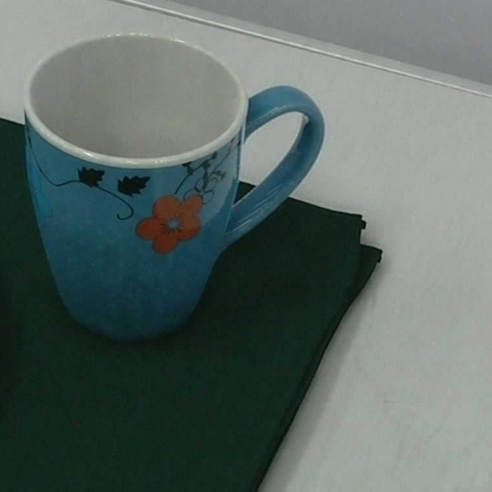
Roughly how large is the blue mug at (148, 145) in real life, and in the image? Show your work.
Physical size ≈ 10.3 cm
Opposite edges: (49, 265), (222, 58)
Size in the image = √((222 - 49)² + (265 - 58)²) = 270 px
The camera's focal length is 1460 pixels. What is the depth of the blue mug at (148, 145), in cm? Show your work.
Depth = focal length × physical size / size in the image = 1460 × 10.3 / 270 = 55.7 cm
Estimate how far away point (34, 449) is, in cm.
54.2
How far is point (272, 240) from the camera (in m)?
0.630
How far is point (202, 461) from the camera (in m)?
0.529
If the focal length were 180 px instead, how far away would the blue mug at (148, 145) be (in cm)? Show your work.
Depth = focal length × physical size / size in the image = 180 × 10.3 / 270 = 6.9 cm
